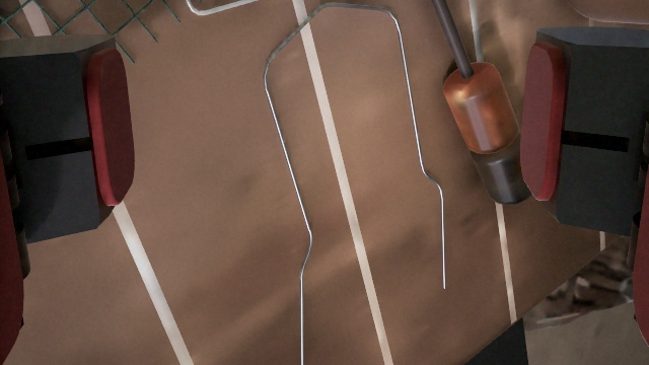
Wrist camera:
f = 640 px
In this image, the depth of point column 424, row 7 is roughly 290 millimeters.
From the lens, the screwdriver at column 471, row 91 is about 290 millimeters away.
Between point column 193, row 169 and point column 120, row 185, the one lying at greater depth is point column 193, row 169.
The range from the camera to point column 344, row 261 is 299 millimeters.
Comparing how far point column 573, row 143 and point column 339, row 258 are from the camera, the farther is point column 339, row 258.
